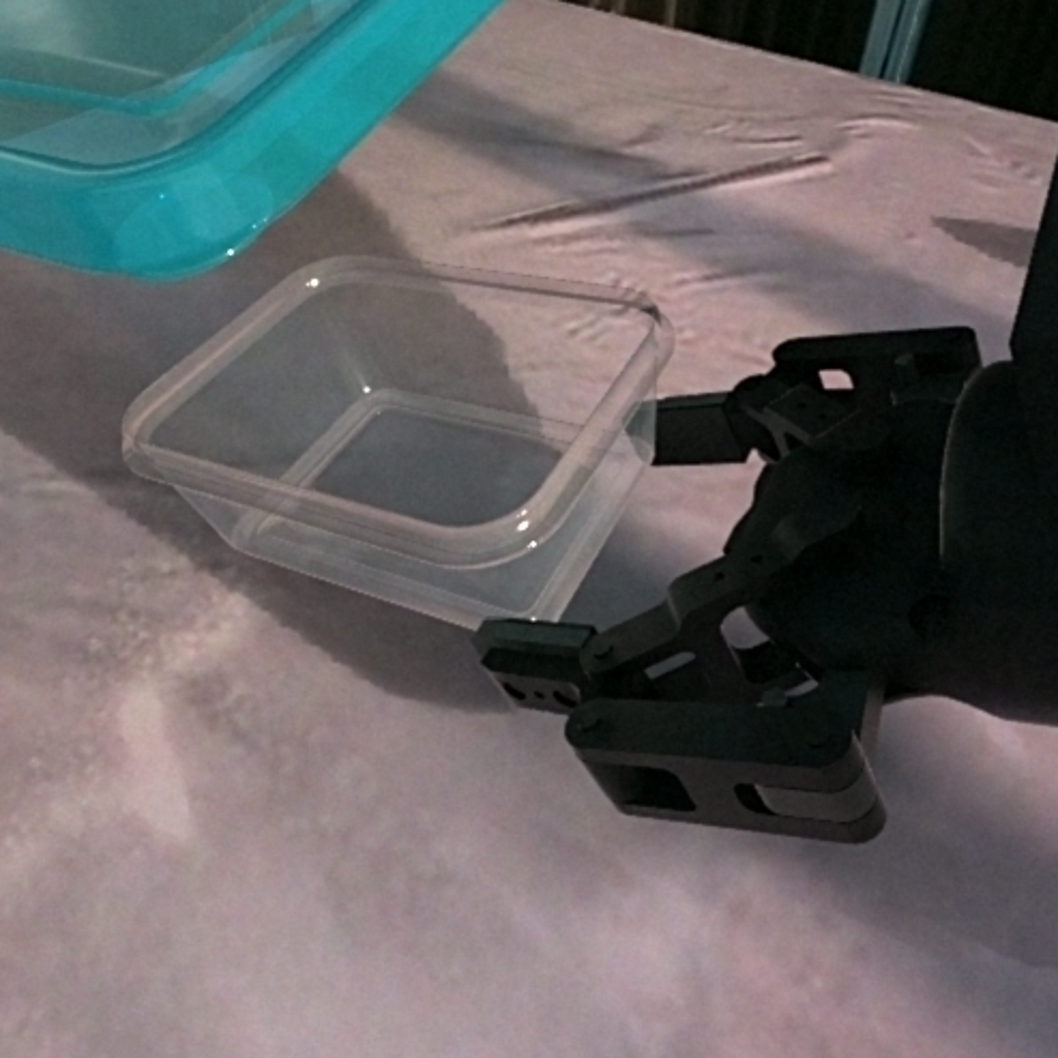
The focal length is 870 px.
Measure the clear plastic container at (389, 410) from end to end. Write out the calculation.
Physical size ≈ 14.0 cm
Edges: (204, 343), (637, 487)
Size in pixels = √((637 - 204)² + (487 - 343)²) = 456 px
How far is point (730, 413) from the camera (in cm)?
25.5
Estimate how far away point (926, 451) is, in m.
0.199
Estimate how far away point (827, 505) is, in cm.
18.6
